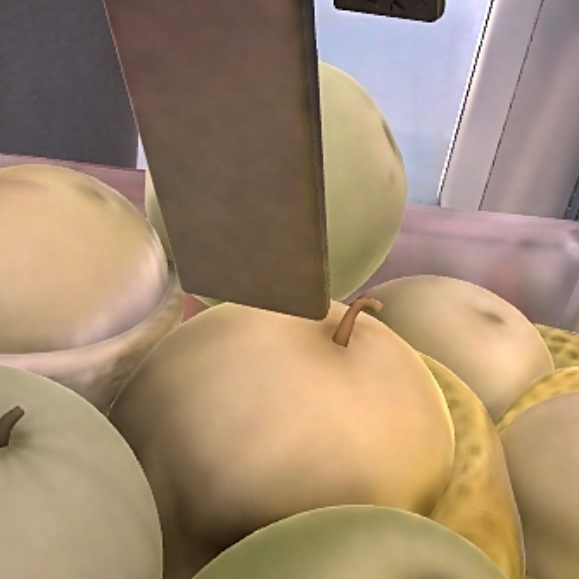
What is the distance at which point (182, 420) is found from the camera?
0.881 ft

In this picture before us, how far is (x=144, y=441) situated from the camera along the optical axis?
27.3 cm

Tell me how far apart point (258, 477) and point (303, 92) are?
0.161 metres

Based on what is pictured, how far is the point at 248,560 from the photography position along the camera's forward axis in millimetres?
214

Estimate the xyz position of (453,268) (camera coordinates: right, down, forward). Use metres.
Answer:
(0.075, -0.010, 0.425)

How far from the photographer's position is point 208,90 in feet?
0.396

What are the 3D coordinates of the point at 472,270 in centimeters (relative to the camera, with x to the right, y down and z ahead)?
(8.4, -0.9, 42.5)

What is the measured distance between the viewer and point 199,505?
0.854ft

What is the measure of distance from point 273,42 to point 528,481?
207 millimetres

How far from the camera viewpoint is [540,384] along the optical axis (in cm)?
35.4

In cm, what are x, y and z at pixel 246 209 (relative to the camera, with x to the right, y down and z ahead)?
(-0.6, -1.2, 13.8)

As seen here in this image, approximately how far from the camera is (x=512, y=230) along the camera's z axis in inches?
16.39

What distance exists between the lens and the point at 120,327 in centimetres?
30.1

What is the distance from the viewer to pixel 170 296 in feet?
1.057
